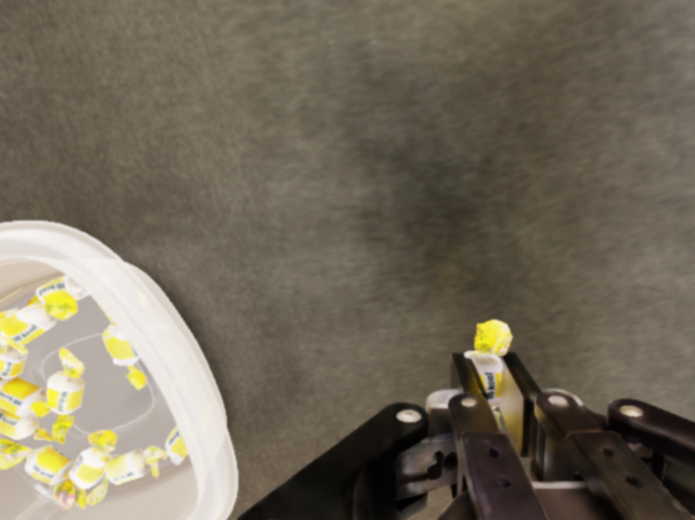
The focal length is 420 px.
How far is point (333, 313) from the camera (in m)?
0.228
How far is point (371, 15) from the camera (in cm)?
19.8
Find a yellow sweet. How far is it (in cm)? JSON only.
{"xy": [20, 394], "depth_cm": 22.8}
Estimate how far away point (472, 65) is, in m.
0.202
